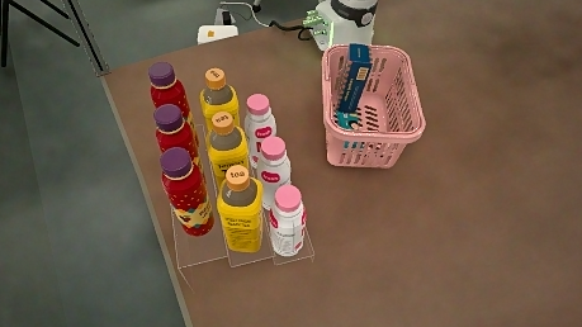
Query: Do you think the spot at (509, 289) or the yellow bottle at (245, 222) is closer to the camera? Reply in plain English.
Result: The yellow bottle at (245, 222) sits closer.
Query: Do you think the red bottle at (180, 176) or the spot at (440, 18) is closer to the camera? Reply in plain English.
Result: The red bottle at (180, 176) sits closer.
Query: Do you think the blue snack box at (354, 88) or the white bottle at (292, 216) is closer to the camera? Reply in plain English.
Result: The white bottle sits closer.
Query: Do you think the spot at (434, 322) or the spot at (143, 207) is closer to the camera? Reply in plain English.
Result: The spot at (434, 322) sits closer.
